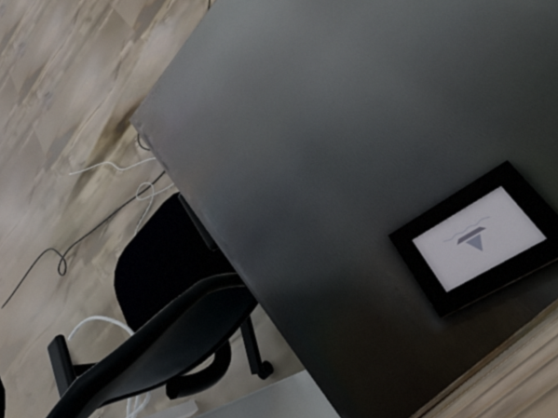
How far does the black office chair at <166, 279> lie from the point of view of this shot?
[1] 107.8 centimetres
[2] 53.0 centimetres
[1]
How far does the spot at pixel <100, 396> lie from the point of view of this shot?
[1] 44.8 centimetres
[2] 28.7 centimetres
[1]
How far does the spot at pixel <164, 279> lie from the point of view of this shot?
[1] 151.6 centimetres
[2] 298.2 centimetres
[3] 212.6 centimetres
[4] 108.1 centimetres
[4]
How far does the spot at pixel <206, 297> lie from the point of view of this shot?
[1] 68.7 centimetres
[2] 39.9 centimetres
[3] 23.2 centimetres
[1]
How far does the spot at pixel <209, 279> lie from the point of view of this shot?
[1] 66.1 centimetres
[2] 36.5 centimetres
[1]
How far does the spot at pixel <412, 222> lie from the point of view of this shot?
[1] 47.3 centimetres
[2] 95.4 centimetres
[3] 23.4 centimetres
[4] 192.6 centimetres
[1]
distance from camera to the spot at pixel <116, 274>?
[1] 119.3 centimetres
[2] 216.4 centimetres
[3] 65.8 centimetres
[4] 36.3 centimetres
[1]
